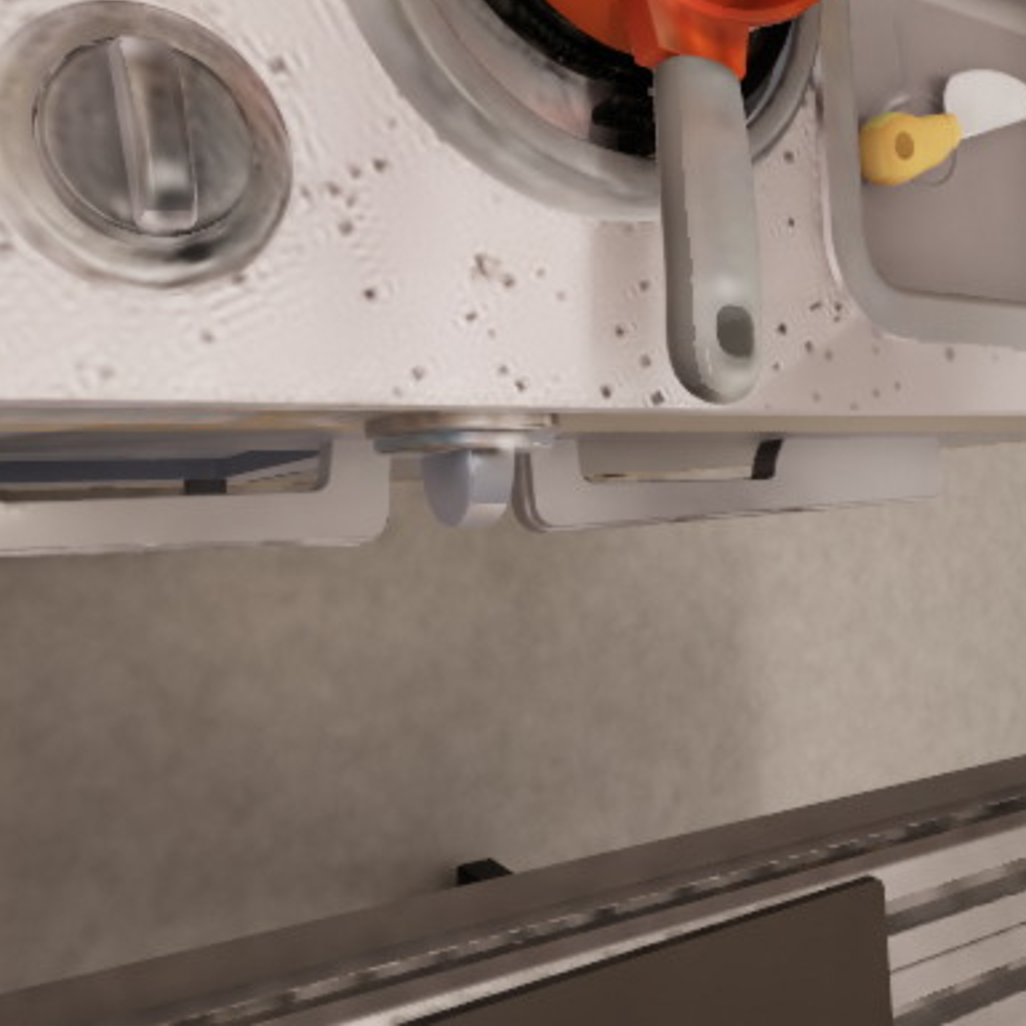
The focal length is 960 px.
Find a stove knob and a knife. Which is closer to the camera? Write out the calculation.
Stove knob: at (169, 145), depth ≈ 16.2 cm
Knife: at (1000, 105), depth ≈ 40.9 cm
Comparison: 16.2 < 40.9
Answer: stove knob
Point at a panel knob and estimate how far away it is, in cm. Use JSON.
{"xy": [457, 478], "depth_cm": 25.9}
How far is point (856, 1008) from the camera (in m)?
0.17
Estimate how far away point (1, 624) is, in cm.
68.9
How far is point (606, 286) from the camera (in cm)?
22.9
